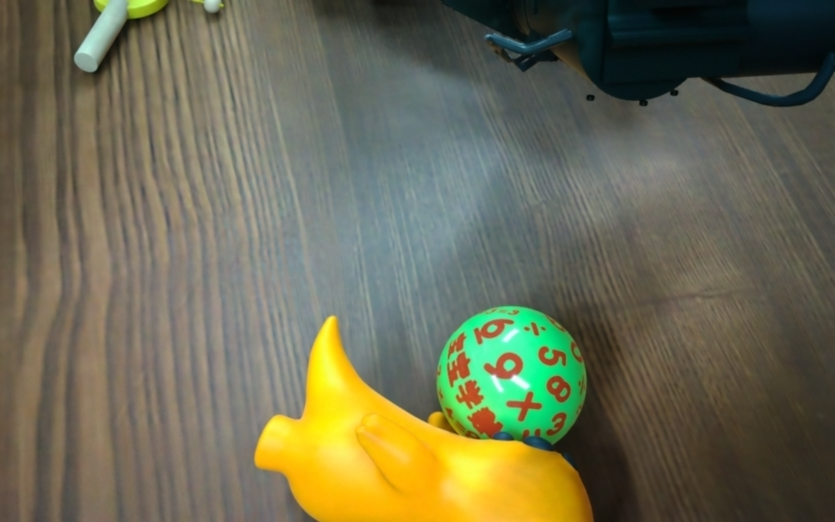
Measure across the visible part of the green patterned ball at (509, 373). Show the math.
Physical size ~ 6.4 cm
Edge pixels: (437, 369), (586, 379)
Size in the image = sqrt((586 - 437)**2 + (379 - 369)**2) = 149 px
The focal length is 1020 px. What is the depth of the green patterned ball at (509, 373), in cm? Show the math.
Depth = focal length * physical size / size in the image = 1020 * 6.4 / 149 = 43.8 cm
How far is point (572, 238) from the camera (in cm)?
54.8
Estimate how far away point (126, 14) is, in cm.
65.0
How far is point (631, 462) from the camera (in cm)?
46.6
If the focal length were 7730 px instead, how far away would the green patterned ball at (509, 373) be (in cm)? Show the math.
Depth = focal length * physical size / size in the image = 7730 * 6.4 / 149 = 332.0 cm
